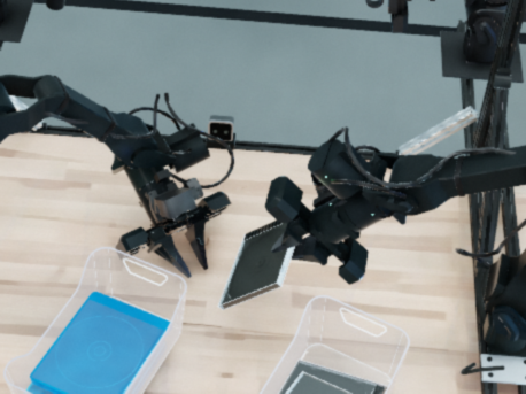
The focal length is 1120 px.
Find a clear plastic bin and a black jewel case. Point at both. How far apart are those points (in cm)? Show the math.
Clear plastic bin: at (371, 362), depth ~ 165.0 cm
Black jewel case: at (246, 280), depth ~ 163.2 cm
Gap in the image plane ~ 22.0 cm
Depth gap = 165.0 - 163.2 = 1.8 cm
Total distance = sqrt(gap in the image plane**2 + depth gap**2) = sqrt(22.0**2 + 1.8**2) = 22.1 cm
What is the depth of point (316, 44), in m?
3.272
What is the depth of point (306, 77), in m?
3.173
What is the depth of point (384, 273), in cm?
177.7
